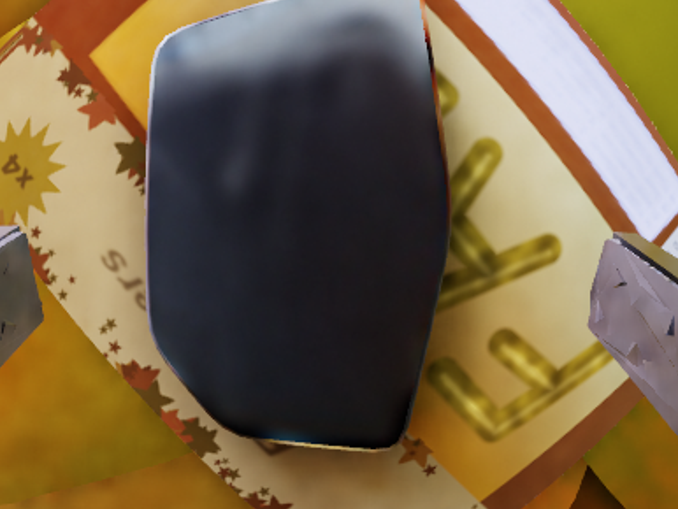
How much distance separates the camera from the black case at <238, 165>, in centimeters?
10.7

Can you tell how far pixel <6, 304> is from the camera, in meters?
0.062

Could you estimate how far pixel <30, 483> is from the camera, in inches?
5.2

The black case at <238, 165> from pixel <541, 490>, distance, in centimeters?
12.5

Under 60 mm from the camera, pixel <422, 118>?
Nope.

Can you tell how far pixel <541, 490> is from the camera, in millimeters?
135

